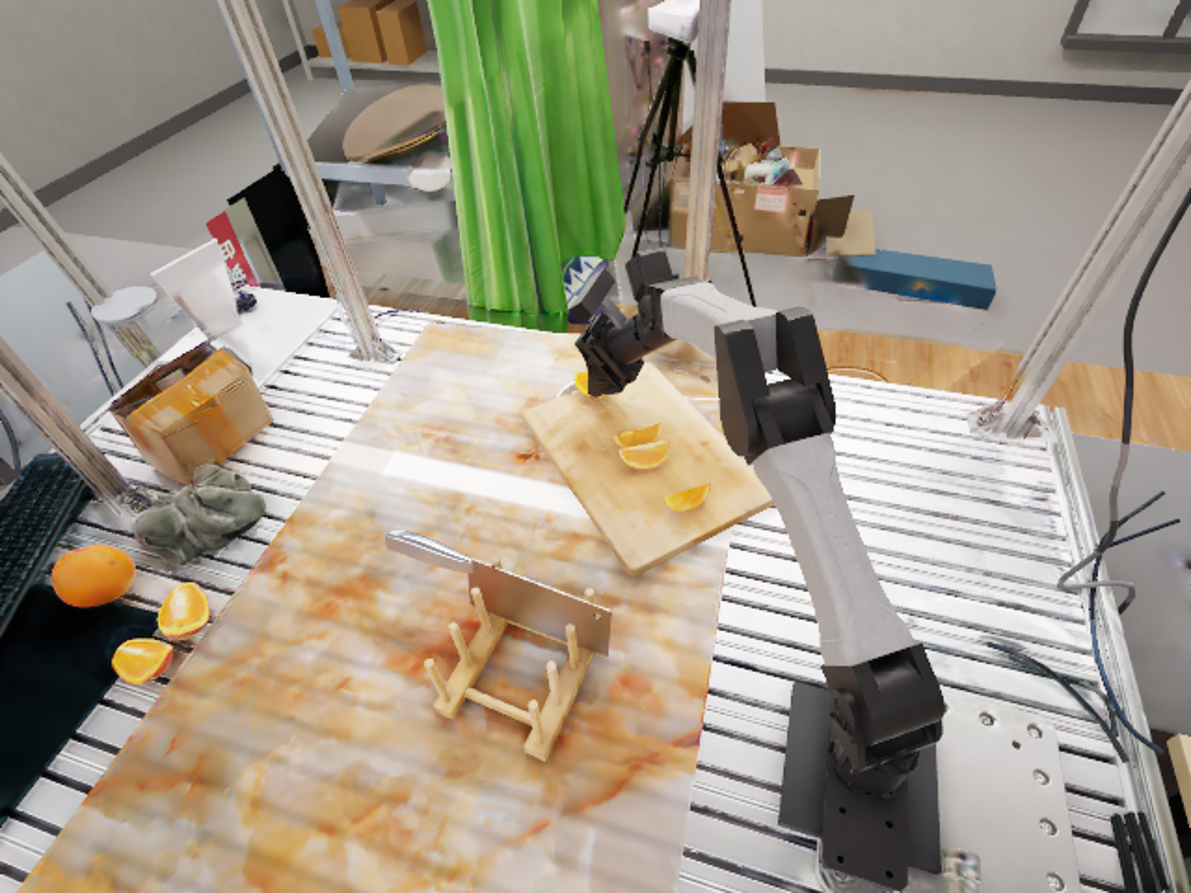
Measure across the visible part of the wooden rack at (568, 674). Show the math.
True size ≈ 13.8 cm
Edges: (456, 646), (572, 699)
Size in the image = sqrt((572 - 456)^2 + (699 - 646)^2) = 128 px
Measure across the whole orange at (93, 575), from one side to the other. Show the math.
True size ≈ 7.4 cm
Edges: (93, 545), (93, 606)
Size in the image = 606 - 545 = 61 px
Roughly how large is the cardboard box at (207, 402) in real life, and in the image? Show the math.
True size ≈ 19.8 cm
Edges: (139, 452), (252, 370)
Size in the image = sqrt((252 - 139)^2 + (452 - 370)^2) = 140 px
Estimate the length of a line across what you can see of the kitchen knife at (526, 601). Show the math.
True size ≈ 28.6 cm
Edges: (385, 546), (610, 635)
Size in the image = sqrt((610 - 385)^2 + (635 - 546)^2) = 242 px
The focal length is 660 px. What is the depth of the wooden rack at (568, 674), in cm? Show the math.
Distance from the camera = focal length * true size / size in the image = 660 * 13.8 / 128 = 71.2 cm
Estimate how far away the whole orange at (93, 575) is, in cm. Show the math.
Distance from the camera = focal length * true size / size in the image = 660 * 7.4 / 61 = 80.1 cm
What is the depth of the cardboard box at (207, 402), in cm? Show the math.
Distance from the camera = focal length * true size / size in the image = 660 * 19.8 / 140 = 93.3 cm
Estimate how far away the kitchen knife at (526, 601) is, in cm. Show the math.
Distance from the camera = focal length * true size / size in the image = 660 * 28.6 / 242 = 78.0 cm
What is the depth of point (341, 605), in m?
0.824
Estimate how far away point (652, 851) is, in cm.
62.6
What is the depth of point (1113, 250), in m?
0.744
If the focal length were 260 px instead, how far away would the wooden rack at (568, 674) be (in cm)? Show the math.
Distance from the camera = focal length * true size / size in the image = 260 * 13.8 / 128 = 28.0 cm
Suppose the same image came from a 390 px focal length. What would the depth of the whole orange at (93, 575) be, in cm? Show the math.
Distance from the camera = focal length * true size / size in the image = 390 * 7.4 / 61 = 47.3 cm
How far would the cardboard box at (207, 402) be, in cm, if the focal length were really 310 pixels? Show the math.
Distance from the camera = focal length * true size / size in the image = 310 * 19.8 / 140 = 43.8 cm
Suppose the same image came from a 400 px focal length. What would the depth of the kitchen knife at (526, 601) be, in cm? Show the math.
Distance from the camera = focal length * true size / size in the image = 400 * 28.6 / 242 = 47.3 cm
